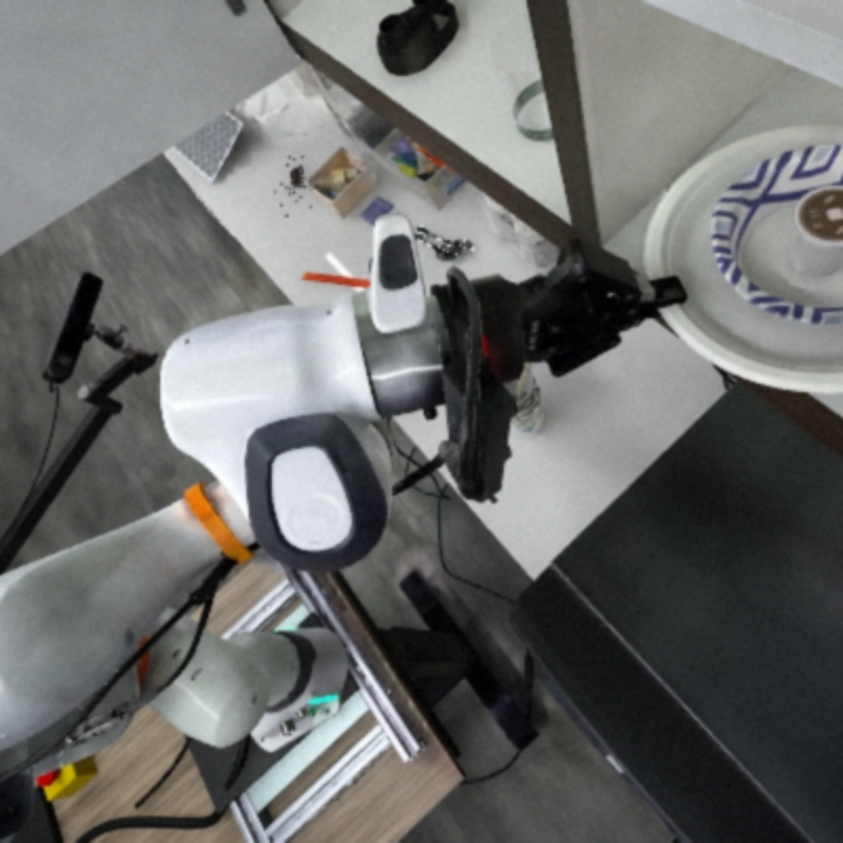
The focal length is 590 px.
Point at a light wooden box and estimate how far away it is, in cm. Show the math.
Location: (342, 157)
Edge pixels: (322, 162), (362, 202)
Size in the image = sqrt((362 - 322)**2 + (202 - 162)**2) = 57 px
Actual size ~ 15.4 cm
Distance from the camera = focal length * actual size / size in the image = 590 * 15.4 / 57 = 159.4 cm
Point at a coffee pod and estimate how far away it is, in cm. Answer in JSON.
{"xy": [818, 251], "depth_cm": 39.4}
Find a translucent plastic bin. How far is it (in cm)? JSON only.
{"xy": [433, 188], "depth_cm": 139.9}
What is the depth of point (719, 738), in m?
0.551
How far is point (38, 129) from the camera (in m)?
0.768
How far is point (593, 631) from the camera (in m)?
0.617
